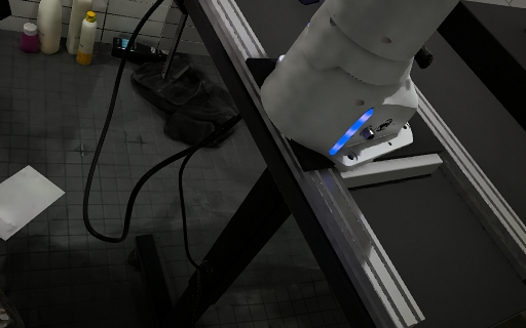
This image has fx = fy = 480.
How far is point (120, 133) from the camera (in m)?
1.661
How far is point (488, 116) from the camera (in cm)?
85.3
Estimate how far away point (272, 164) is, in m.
0.592
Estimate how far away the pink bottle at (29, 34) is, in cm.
168.8
